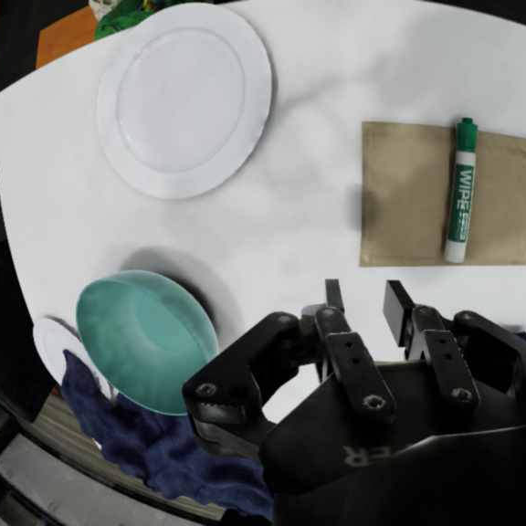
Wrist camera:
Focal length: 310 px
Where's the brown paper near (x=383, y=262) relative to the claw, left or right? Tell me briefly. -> Hmm, right.
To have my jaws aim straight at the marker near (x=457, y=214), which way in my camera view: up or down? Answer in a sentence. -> It's up.
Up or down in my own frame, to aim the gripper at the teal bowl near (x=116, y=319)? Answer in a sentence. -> You'd move down.
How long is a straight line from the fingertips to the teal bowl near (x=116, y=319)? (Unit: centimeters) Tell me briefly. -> About 30.4 cm from the teal bowl near (x=116, y=319).
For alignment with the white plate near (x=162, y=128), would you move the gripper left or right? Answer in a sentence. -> Pretty sure it's left.
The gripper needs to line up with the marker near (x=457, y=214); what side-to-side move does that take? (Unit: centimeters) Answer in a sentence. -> It's 9.0 cm right.
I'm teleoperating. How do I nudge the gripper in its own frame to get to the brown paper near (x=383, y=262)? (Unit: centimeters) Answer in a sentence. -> Move 3.6 cm right, 1.5 cm down and 9.7 cm forward.
